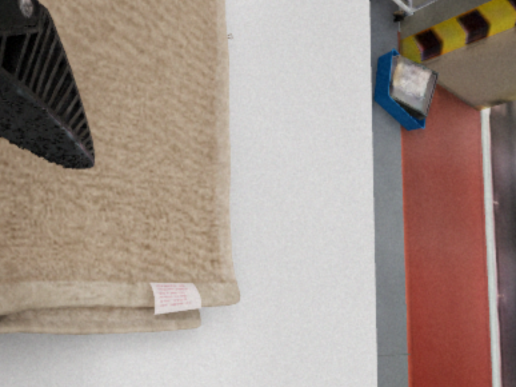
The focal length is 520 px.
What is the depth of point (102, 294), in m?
0.28
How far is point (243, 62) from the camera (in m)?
0.37
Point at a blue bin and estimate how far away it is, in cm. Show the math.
Pixel: (388, 92)
Edges: (394, 118), (410, 60)
Apparent size = sqrt((410 - 394)**2 + (118 - 60)**2) = 60 px
True size ~ 23.0 cm
Depth = focal length * true size / apparent size = 520 * 23.0 / 60 = 199.3 cm
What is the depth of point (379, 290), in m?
1.95
